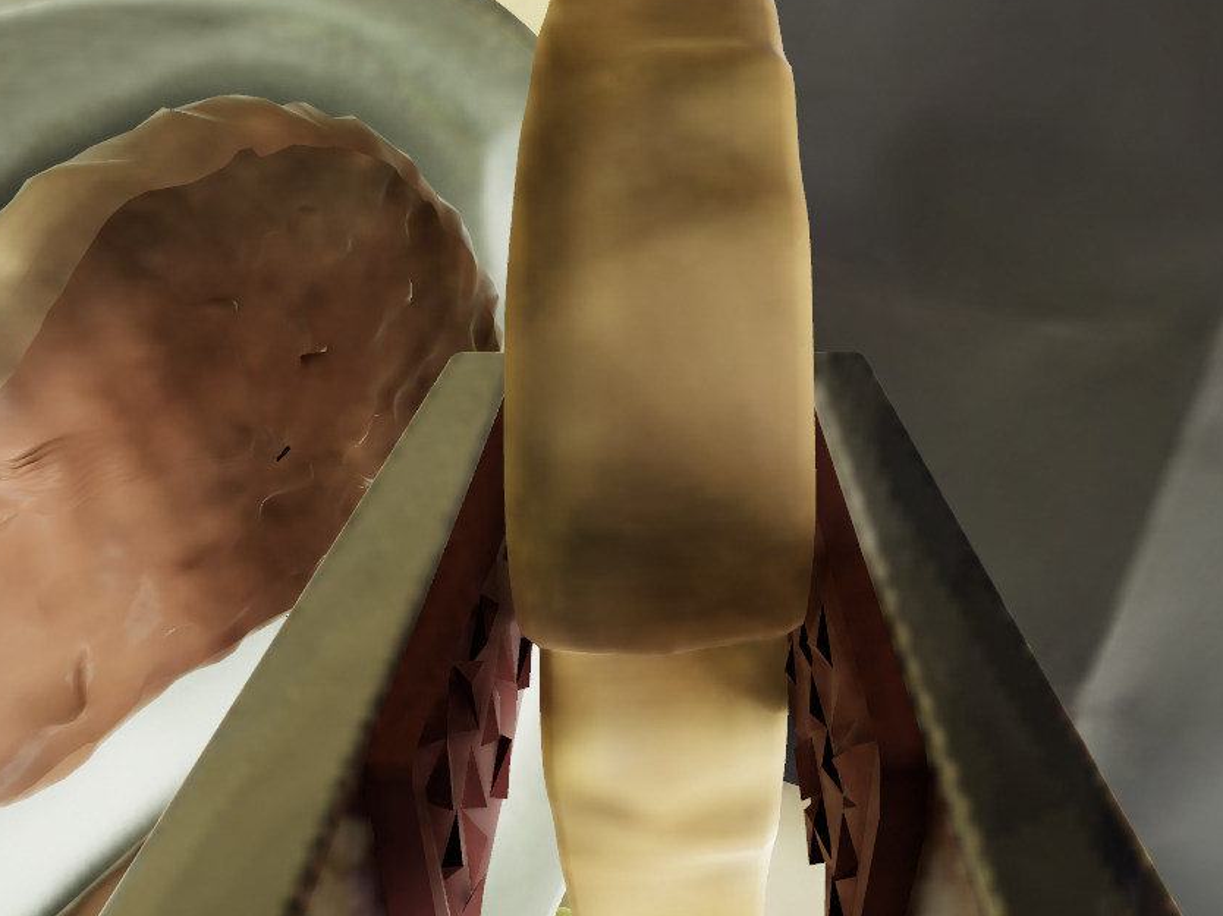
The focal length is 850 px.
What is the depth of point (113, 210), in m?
0.09
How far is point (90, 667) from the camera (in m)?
0.10
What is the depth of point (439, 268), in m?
0.14
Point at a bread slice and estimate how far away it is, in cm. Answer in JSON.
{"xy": [644, 387], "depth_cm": 4.5}
